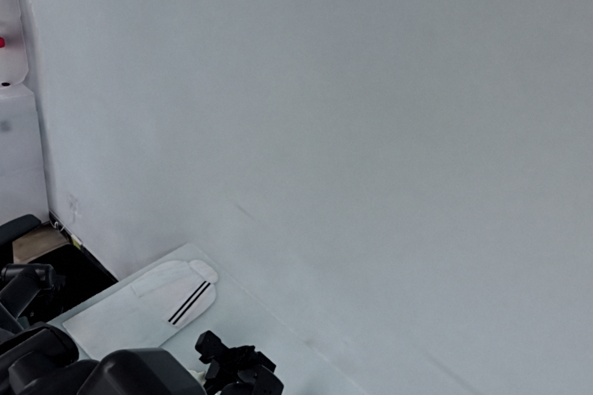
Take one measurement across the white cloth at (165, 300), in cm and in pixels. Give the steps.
Physical size ≈ 50.7 cm
Opposite edges: (84, 350), (215, 271)
Size in the image = √((215 - 84)² + (350 - 271)²) = 153 px
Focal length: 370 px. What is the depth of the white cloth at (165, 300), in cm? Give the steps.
Depth = focal length × physical size / size in the image = 370 × 50.7 / 153 = 122.6 cm
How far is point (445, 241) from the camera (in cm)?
87.6
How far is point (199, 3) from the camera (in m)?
1.031
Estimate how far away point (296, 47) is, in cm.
91.0
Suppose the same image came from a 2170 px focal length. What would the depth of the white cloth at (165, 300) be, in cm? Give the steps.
Depth = focal length × physical size / size in the image = 2170 × 50.7 / 153 = 719.1 cm
